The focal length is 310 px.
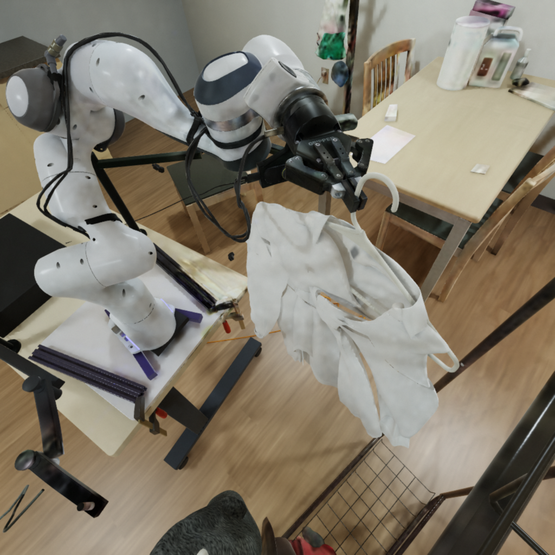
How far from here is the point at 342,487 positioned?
54.09 inches

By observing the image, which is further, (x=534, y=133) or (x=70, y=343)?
(x=534, y=133)

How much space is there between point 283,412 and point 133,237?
3.966ft

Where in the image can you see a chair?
(471, 244)

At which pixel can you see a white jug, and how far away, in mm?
(488,69), 1697 mm

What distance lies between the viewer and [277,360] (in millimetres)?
1732

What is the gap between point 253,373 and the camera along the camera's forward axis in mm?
1697

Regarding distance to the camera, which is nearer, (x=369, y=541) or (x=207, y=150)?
(x=207, y=150)

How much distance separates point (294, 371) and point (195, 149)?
4.555 ft

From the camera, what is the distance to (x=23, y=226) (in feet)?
4.120

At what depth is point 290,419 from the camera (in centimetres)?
154.9

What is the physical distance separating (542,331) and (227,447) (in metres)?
1.771

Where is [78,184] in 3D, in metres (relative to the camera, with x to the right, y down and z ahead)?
(-0.426, -0.199, 0.674)

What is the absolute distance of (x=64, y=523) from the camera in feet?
4.486

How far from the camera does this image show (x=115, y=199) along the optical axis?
1.138 metres

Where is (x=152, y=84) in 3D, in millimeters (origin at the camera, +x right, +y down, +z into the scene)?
(-226, -349, 569)

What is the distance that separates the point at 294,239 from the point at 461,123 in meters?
1.544

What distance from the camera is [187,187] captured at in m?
1.957

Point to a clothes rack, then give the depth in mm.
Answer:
(470,530), 119 mm

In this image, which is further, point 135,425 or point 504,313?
point 504,313
